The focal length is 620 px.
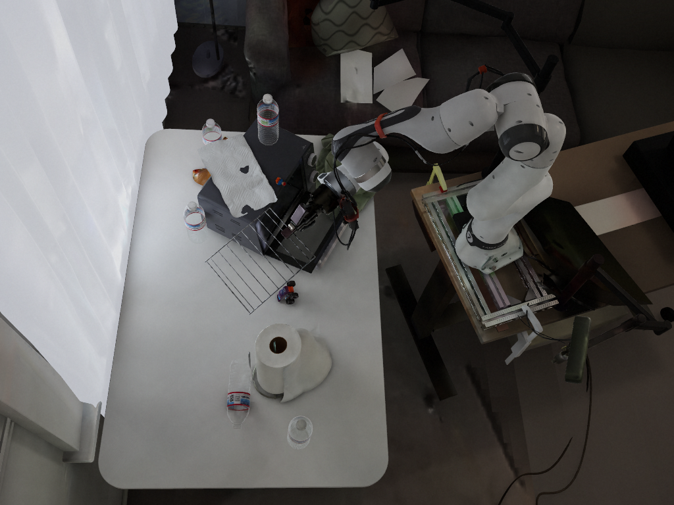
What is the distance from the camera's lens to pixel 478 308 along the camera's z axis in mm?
1935

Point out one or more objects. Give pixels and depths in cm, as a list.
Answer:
- white paper towel roll [310, 349]: 165.2 cm
- water bottle [268, 137]: 191.3 cm
- clear bottle [235, 397]: 172.4 cm

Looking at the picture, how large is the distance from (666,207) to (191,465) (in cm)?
177.6

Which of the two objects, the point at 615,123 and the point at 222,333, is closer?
the point at 222,333

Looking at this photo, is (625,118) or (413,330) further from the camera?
(625,118)

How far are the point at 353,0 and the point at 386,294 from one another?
1.312 metres

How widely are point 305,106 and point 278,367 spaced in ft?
4.871

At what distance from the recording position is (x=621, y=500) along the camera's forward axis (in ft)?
8.160

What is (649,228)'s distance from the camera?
2.168 meters

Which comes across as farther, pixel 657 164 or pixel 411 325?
pixel 411 325

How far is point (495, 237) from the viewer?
6.005 feet

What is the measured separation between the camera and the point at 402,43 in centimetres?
293.1

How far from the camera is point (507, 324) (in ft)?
6.432

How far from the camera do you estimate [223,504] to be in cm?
233.6

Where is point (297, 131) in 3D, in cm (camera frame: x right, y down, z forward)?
(-16.9, -52.0, 266.8)

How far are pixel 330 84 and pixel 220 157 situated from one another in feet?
3.377

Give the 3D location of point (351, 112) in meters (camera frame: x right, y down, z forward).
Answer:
(0.062, -0.616, 2.714)

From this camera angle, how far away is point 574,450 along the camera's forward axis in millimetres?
2560
